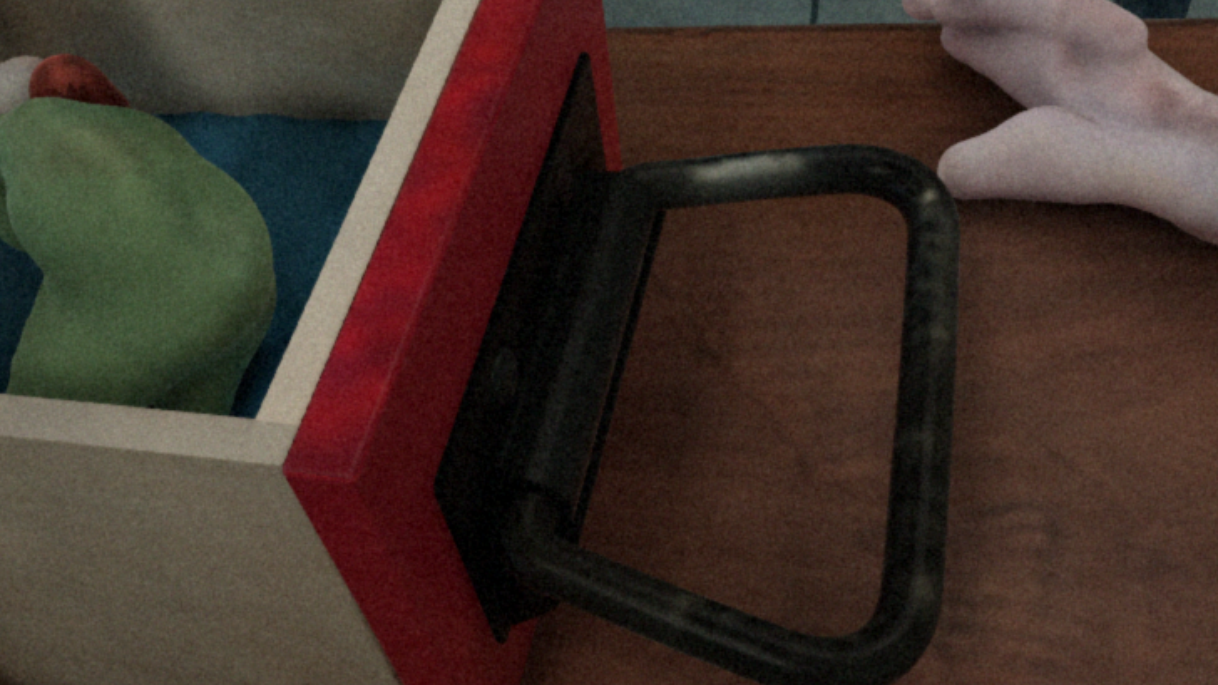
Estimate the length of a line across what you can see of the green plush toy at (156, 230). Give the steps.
Physical size ≈ 3.2 cm
Endpoints: (28, 253), (259, 212)
Size in the image = √((259 - 28)² + (253 - 212)²) = 235 px
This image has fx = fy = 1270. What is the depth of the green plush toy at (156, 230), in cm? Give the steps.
Distance = focal length · physical size / size in the image = 1270 · 3.2 / 235 = 17.3 cm
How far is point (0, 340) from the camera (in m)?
0.215
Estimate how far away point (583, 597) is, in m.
0.168
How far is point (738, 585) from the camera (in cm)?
21.5
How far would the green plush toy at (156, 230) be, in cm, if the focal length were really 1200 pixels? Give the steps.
Distance = focal length · physical size / size in the image = 1200 · 3.2 / 235 = 16.3 cm
